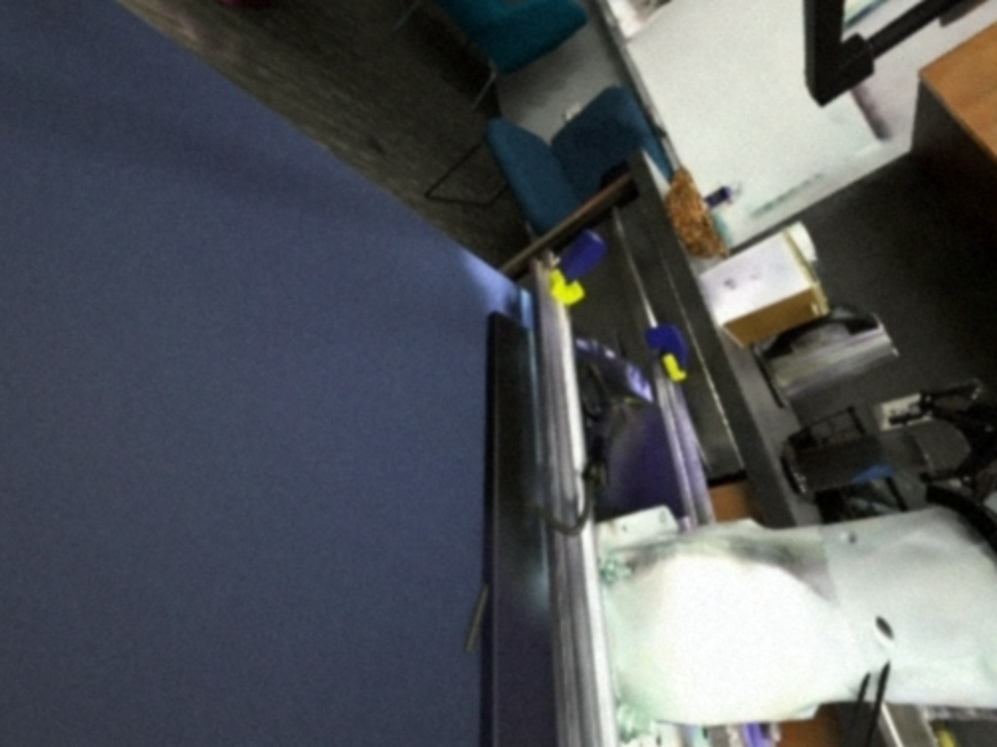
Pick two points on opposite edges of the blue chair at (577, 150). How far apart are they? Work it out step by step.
Actual span ≈ 87.3 cm
Edges: (459, 203), (645, 121)
Span in the image = √((645 - 459)² + (203 - 121)²) = 203 px
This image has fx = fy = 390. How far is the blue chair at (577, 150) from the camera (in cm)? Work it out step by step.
Depth = focal length × actual span / span in the image = 390 × 87.3 / 203 = 167.7 cm
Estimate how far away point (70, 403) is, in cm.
13.2
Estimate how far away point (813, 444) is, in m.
0.720
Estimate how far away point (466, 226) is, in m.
1.762
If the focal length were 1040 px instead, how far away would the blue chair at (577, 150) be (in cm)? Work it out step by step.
Depth = focal length × actual span / span in the image = 1040 × 87.3 / 203 = 447.3 cm
